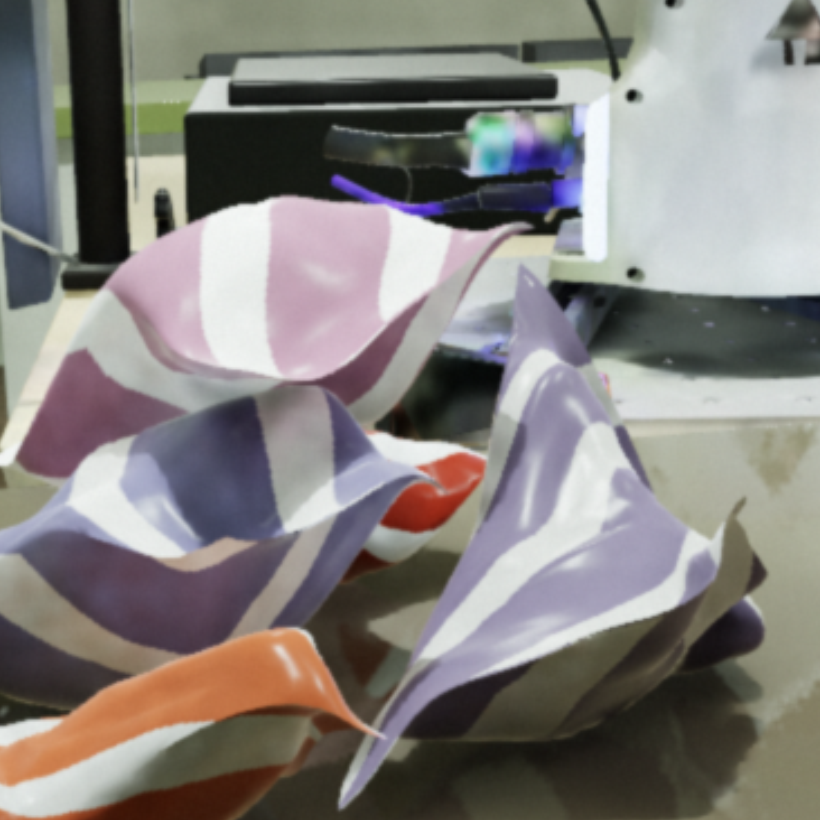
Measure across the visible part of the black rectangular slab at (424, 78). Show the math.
Physical size ≈ 23.2 cm
Edges: (228, 83), (555, 75)
Size in the image = sqrt((555 - 228)^2 + (83 - 75)^2) = 327 px
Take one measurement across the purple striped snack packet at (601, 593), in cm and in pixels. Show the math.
Physical size ≈ 5.6 cm
Edges: (466, 547), (759, 647)
Size in the image = sqrt((759 - 466)^2 + (647 - 547)^2) = 310 px
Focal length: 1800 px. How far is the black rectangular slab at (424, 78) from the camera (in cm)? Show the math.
Distance = focal length * physical size / size in the image = 1800 * 23.2 / 327 = 127.7 cm
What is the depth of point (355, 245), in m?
0.306
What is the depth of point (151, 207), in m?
1.490
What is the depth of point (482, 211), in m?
1.271
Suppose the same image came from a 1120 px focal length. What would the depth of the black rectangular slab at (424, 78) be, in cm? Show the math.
Distance = focal length * physical size / size in the image = 1120 * 23.2 / 327 = 79.5 cm
